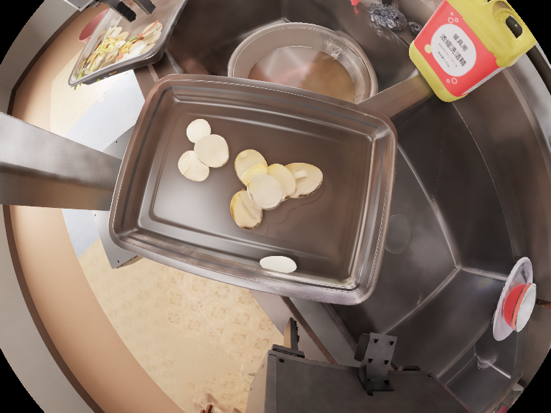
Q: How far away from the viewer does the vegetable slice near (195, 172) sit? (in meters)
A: 0.259 metres
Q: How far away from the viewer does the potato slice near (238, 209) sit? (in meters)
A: 0.254 metres
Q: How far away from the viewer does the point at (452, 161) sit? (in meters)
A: 0.366 metres
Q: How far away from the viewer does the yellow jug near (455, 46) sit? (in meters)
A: 0.175 metres
